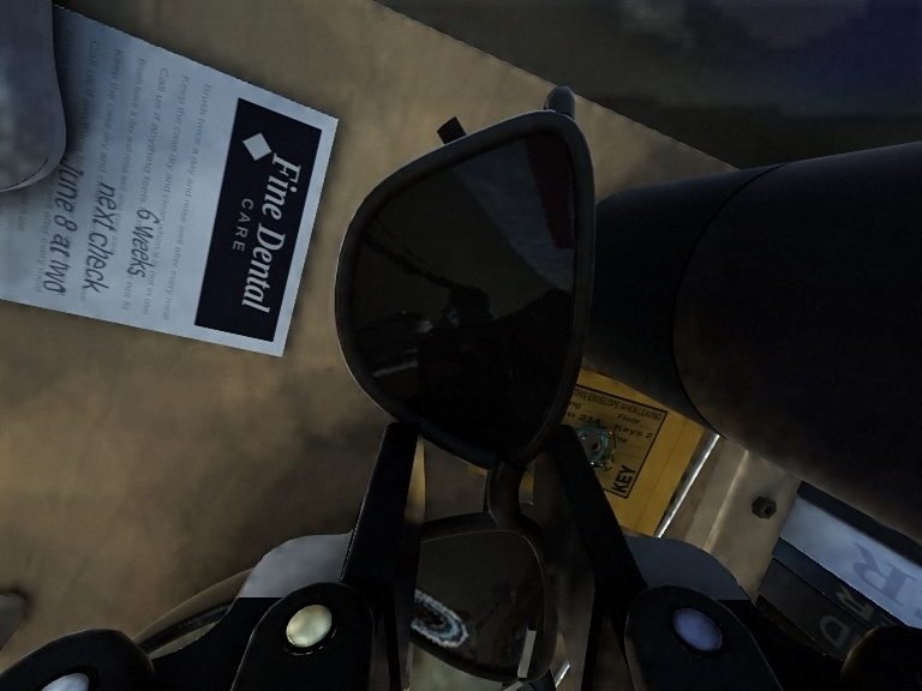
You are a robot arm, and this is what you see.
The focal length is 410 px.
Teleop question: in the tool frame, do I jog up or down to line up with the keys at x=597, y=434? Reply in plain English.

It's down.

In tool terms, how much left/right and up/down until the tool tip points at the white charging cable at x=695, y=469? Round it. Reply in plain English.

Move 14 cm right and 10 cm down.

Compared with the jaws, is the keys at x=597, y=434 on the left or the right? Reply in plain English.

My answer: right.

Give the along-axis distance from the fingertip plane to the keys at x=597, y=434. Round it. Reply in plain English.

Around 11 cm forward.

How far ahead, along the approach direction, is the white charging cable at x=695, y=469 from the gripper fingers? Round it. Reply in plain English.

13 cm ahead.

